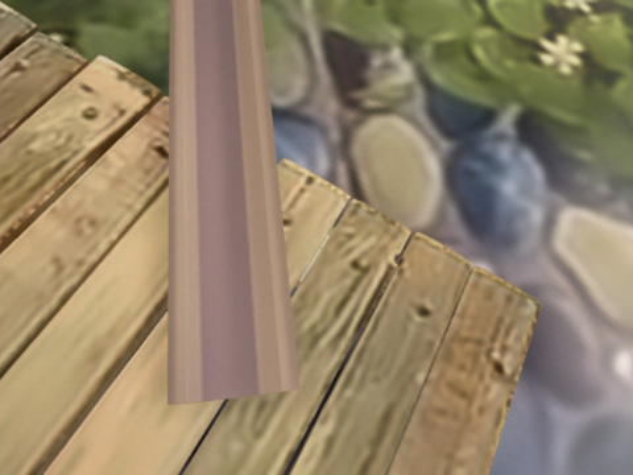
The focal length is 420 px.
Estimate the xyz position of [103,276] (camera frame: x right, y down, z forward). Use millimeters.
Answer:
(-56, 10, 108)

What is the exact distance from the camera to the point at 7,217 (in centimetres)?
11.0

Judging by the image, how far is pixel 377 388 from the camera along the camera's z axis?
0.354 feet

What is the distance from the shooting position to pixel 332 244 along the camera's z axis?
0.122 metres

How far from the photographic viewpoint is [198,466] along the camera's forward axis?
0.095m

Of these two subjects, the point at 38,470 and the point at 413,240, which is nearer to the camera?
the point at 38,470

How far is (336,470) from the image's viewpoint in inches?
3.91

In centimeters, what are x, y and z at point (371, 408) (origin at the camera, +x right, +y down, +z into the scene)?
(1.4, 4.3, 10.6)

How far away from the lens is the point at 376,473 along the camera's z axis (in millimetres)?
101

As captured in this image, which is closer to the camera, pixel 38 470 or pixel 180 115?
pixel 38 470

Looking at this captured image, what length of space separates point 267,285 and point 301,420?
0.034 meters

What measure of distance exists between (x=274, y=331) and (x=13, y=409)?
6.2cm

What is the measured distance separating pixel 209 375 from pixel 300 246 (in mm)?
43

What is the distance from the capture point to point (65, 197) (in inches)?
4.51

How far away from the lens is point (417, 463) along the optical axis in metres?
0.103

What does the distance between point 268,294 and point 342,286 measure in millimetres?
23

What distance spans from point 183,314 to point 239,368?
0.061 feet

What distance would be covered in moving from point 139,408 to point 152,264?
36mm

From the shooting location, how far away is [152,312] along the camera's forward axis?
107mm

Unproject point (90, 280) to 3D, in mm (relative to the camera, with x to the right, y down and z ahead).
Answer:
(-59, 11, 107)
